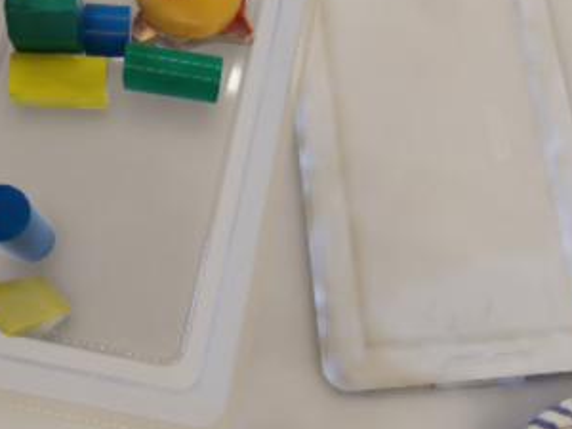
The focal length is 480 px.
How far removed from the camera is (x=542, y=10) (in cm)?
40.8

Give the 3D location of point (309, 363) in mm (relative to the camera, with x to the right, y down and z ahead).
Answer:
(12, 94, 302)

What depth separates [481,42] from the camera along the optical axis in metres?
0.393

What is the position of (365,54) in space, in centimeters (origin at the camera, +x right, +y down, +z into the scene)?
(5.1, -11.3, 36.5)

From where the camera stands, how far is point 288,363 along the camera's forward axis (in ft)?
0.979

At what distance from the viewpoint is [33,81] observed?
28.5 centimetres

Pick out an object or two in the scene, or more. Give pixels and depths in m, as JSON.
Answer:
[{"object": "green cylinder", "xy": [145, 63], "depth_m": 0.292}, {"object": "toy food", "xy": [241, 21], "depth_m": 0.335}, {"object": "off-white rectangular slab", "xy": [452, 191], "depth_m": 0.353}, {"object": "dark green block", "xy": [56, 12], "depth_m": 0.277}]

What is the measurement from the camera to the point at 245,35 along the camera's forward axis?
333 mm

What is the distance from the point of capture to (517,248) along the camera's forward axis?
35.4 cm

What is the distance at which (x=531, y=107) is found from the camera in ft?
1.274

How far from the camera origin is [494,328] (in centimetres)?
33.3
